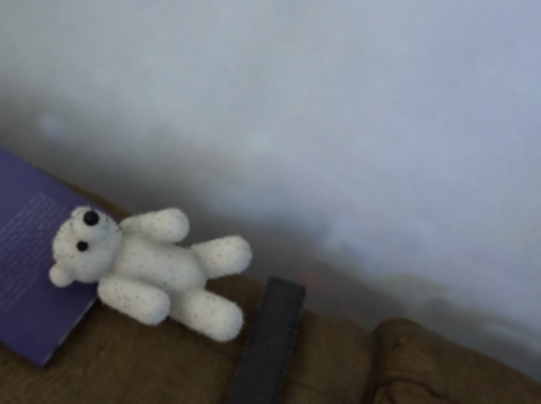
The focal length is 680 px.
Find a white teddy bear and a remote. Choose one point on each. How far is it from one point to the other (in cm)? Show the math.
White teddy bear: at (99, 253), depth ≈ 59.0 cm
Remote: at (283, 315), depth ≈ 64.8 cm
Offset across the image ≈ 17.5 cm
Depth offset = 64.8 - 59.0 = 5.8 cm
Total distance = √(offset across the image² + depth offset²) = √(17.5² + 5.8²) = 18.4 cm
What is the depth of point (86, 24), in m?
0.707
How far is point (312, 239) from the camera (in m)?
0.820
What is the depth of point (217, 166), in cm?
78.5
